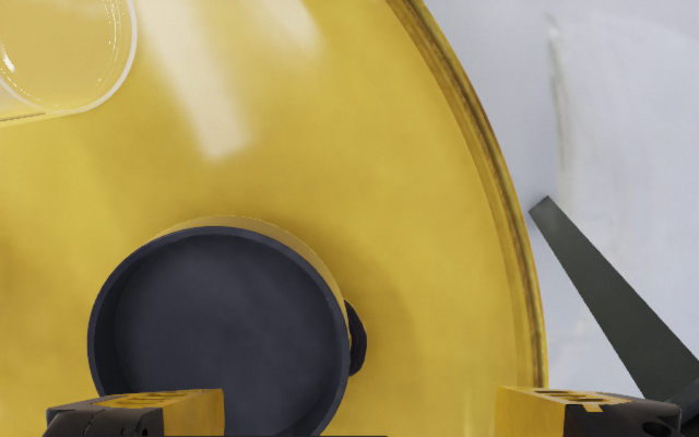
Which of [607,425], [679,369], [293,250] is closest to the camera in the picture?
[607,425]

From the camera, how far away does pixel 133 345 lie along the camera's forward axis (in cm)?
26.1

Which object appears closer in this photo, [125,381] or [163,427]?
[163,427]

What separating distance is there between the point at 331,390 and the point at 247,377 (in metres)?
0.036

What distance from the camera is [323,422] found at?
24.9cm

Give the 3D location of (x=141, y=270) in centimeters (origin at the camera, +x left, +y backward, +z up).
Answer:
(7.7, -25.3, -1.9)

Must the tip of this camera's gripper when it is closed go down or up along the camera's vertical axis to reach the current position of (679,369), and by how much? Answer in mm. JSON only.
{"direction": "down", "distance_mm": 39}

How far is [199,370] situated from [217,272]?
0.041m

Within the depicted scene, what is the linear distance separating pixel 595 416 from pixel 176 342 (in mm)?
167

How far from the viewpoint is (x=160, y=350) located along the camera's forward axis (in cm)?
26.3

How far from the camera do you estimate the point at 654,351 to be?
489mm

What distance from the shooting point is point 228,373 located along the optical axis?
26.7 centimetres

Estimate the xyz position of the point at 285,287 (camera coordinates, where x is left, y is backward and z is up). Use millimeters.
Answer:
(24, -256, -26)

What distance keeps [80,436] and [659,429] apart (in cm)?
11.9

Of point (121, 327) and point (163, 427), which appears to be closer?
point (163, 427)

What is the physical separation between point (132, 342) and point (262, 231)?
7.1cm

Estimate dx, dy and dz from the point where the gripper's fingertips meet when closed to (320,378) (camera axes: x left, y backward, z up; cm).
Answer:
(1.5, -4.6, -0.1)

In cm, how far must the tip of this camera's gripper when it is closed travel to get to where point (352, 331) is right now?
5.0

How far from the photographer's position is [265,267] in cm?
25.4

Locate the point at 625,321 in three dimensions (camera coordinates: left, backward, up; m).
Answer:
(-0.225, -0.559, -0.084)

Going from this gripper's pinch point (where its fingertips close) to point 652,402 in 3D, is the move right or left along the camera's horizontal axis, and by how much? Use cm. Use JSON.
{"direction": "right", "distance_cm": 6.7}

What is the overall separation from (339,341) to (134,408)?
0.107 meters

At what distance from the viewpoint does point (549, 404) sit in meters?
0.165

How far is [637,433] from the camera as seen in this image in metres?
0.142

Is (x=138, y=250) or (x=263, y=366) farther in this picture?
(x=263, y=366)

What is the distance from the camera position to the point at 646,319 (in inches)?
21.13

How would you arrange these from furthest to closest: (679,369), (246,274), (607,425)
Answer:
(679,369), (246,274), (607,425)
